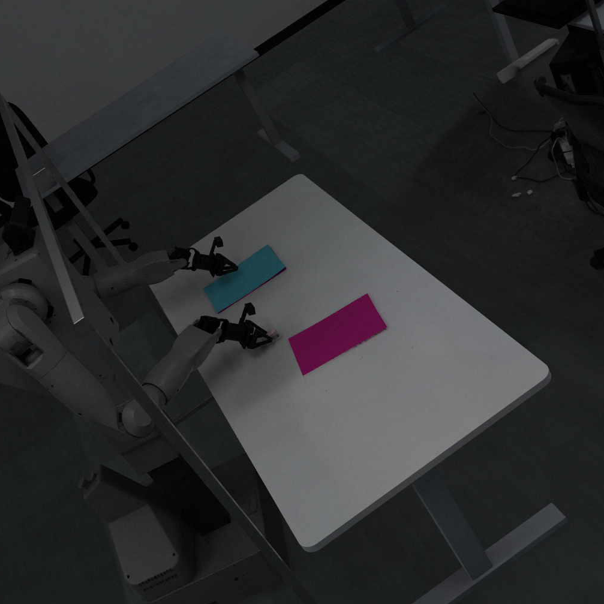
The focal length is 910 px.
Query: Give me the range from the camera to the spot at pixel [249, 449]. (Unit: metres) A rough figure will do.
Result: 2.7 m.
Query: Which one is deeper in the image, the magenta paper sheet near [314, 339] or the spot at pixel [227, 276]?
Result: Probably the spot at pixel [227, 276].
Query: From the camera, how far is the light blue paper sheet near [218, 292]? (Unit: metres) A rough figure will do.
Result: Depth: 3.4 m.
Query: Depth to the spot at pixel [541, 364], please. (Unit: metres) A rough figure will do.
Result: It's about 2.4 m away.
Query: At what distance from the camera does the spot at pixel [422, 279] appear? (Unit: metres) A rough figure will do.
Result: The depth is 2.9 m.
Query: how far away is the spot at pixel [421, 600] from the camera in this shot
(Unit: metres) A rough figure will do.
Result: About 2.9 m.
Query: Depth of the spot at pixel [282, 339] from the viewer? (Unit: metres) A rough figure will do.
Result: That's 3.0 m.
